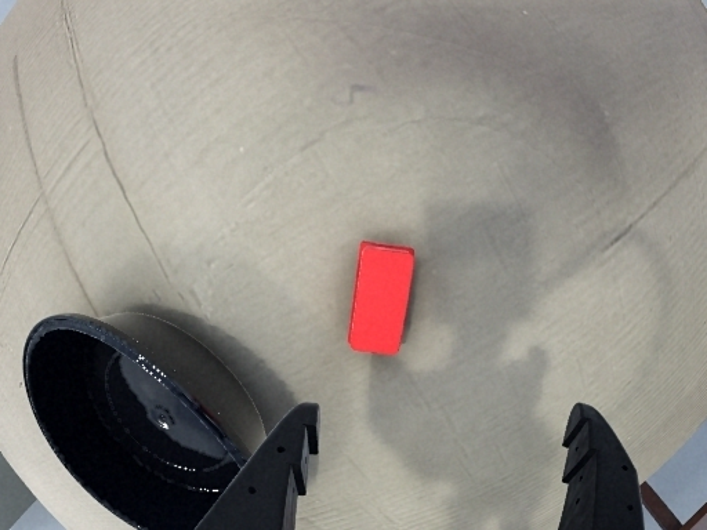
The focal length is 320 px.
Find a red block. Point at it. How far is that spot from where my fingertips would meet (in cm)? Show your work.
Where the fingertips would meet: pixel (389, 405), depth ≈ 6.8 cm
Red block: pixel (384, 326), depth ≈ 10.7 cm
Ahead = object depth - fingertip depth = 10.7 - 6.8 = 3.9 cm
Right of the fingertips ≈ 0.2 cm
Down from the fingertips ≈ -1.1 cm
Distance = sqrt(ahead^2 + right^2 + down^2) = sqrt(3.9^2 + 0.2^2 + (-1.1)^2) = 4.1 cm
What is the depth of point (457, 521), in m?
0.148
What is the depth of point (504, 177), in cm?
11.1
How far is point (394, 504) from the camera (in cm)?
14.4
